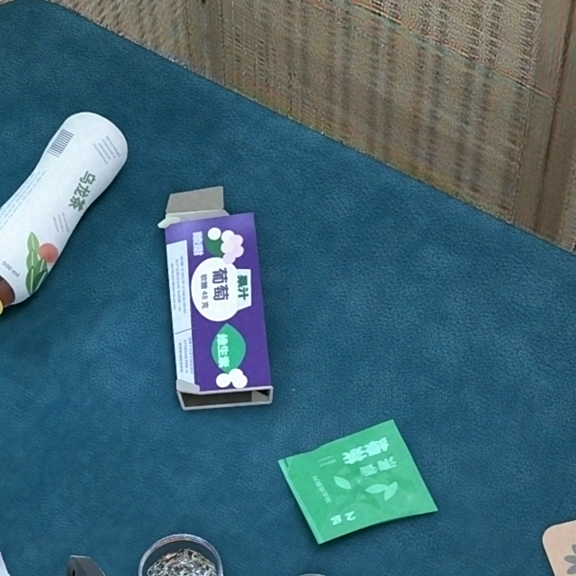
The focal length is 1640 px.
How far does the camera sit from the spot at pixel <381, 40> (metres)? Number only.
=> 1.79
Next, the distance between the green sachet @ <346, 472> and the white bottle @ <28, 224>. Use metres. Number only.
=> 0.33
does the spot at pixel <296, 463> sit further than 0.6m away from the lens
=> Yes
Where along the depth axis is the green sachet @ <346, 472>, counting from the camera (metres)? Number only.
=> 1.24
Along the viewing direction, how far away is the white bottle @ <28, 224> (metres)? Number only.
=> 1.33
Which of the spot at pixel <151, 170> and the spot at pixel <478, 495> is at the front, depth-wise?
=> spot at pixel <478, 495>
